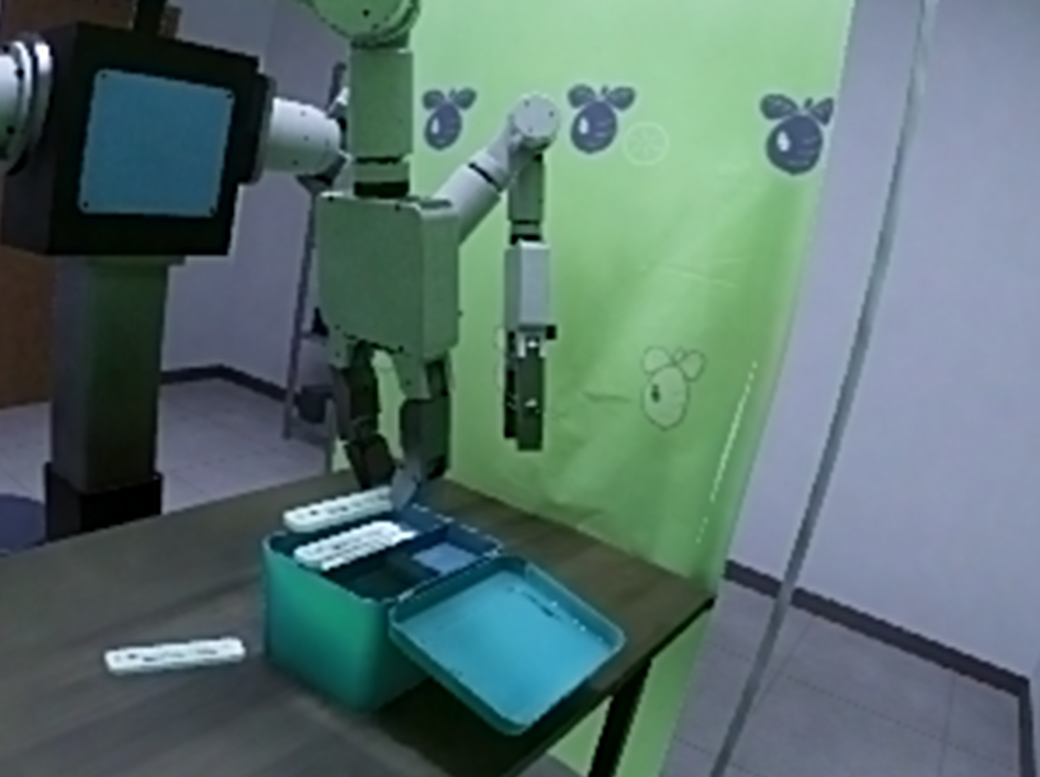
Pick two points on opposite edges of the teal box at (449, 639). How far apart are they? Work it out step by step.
True span: about 36.2 cm
Edges: (262, 631), (619, 647)
Apparent span = sqrt((619 - 262)^2 + (647 - 631)^2) = 357 px
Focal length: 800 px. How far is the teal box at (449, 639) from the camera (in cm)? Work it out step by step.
Depth = focal length * true span / apparent span = 800 * 36.2 / 357 = 81.1 cm
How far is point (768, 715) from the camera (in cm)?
222.3
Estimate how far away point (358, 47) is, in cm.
56.3
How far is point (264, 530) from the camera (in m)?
1.08
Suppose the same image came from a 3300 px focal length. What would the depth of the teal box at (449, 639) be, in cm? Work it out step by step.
Depth = focal length * true span / apparent span = 3300 * 36.2 / 357 = 334.6 cm
